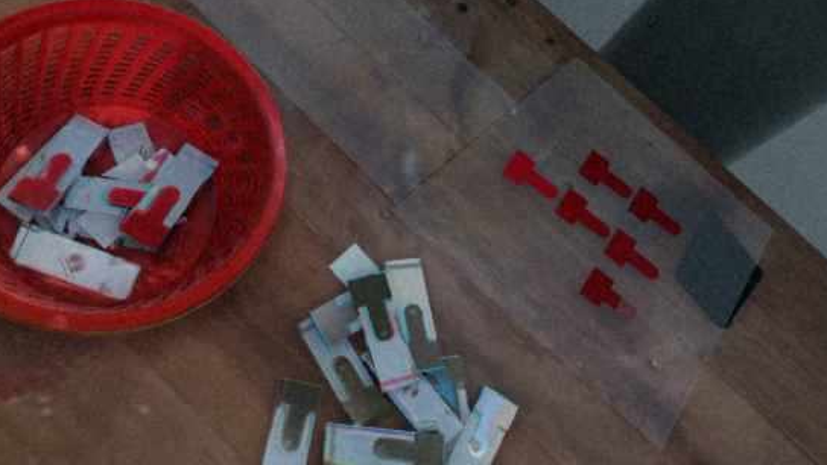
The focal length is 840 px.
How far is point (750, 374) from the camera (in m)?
0.52
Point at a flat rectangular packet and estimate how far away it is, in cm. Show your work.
Position in the image: (417, 307)
Edges: (401, 260), (426, 372)
Apparent span = sqrt((426 - 401)**2 + (372 - 260)**2) = 115 px
Actual span ~ 6.5 cm
Distance = focal length * actual span / apparent span = 840 * 6.5 / 115 = 47.5 cm
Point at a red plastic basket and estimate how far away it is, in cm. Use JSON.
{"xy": [212, 233], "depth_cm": 46.2}
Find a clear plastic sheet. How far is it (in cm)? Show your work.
Position in the image: (677, 316)
Edges: (483, 133), (717, 340)
Apparent span = sqrt((717 - 483)**2 + (340 - 133)**2) = 312 px
Actual span ~ 19.3 cm
Distance = focal length * actual span / apparent span = 840 * 19.3 / 312 = 52.0 cm
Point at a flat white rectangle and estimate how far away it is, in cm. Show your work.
Position in the image: (55, 257)
Edges: (13, 241), (133, 285)
Apparent span = sqrt((133 - 13)**2 + (285 - 241)**2) = 128 px
Actual span ~ 6.5 cm
Distance = focal length * actual span / apparent span = 840 * 6.5 / 128 = 42.7 cm
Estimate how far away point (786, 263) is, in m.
0.56
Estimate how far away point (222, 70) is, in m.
0.44
